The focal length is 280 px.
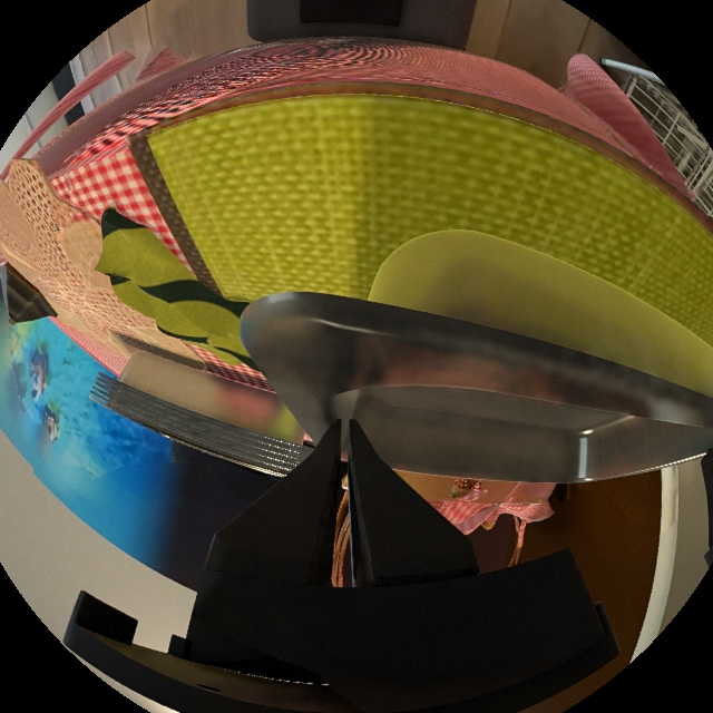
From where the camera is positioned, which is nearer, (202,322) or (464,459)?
(202,322)

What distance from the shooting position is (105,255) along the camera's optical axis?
0.135 m

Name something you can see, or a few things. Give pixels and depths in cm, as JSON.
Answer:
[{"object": "placemat", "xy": [144, 159], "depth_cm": 8.1}, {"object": "silver metal tray", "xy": [530, 367], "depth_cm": 3.5}]

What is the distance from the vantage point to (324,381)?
2.24 inches

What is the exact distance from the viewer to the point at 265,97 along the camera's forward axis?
0.062 meters

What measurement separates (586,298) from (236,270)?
0.160m

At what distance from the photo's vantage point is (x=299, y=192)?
96mm

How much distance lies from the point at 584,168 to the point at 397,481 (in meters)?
0.115

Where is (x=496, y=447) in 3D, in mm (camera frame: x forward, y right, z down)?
(265, 148, 96)

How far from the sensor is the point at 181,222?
11.6cm

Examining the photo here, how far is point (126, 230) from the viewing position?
11.6 centimetres

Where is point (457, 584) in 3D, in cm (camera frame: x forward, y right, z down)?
(3.3, 1.6, 3.7)

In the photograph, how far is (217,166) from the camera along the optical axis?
8.7cm

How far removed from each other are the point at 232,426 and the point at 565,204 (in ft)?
1.087

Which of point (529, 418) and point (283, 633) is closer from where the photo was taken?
point (283, 633)

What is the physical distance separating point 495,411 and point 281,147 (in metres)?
0.259

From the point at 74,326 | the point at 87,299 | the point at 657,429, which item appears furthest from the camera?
the point at 74,326

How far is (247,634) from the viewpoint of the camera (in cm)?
2.6
